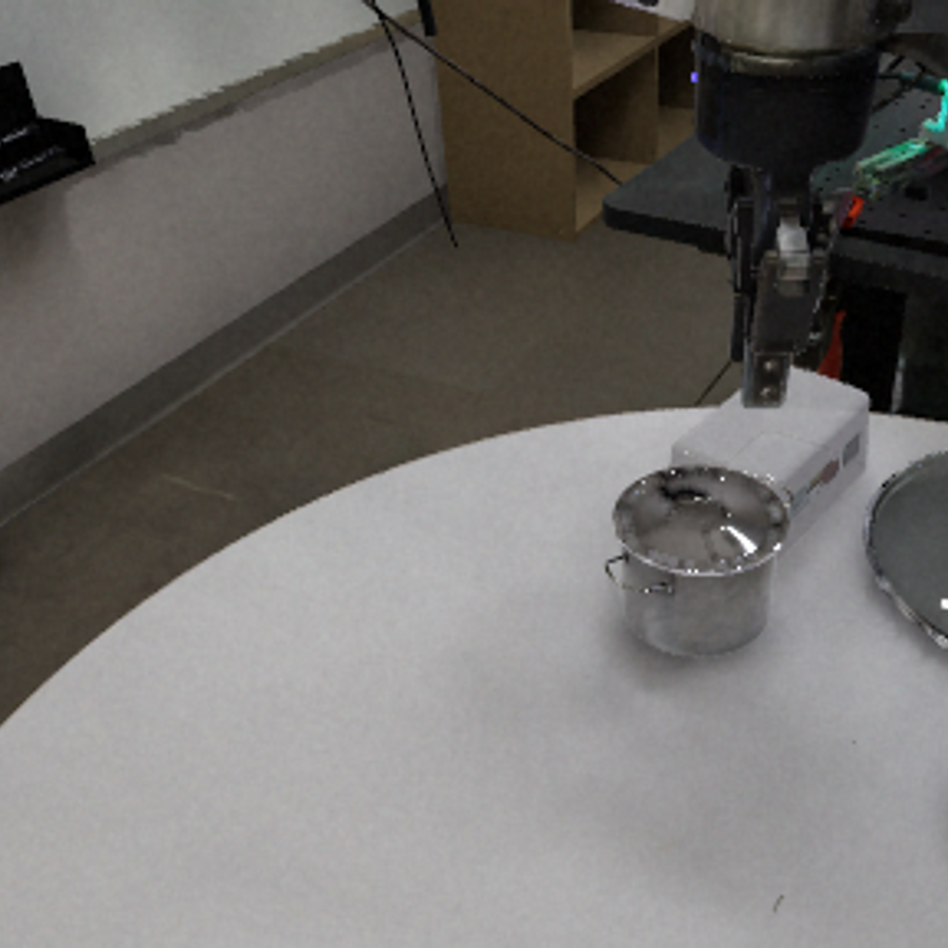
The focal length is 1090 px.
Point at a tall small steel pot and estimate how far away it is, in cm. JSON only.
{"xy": [656, 613], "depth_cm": 61.5}
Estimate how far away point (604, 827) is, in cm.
53.3
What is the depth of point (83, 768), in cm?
57.2
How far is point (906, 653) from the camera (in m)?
0.623
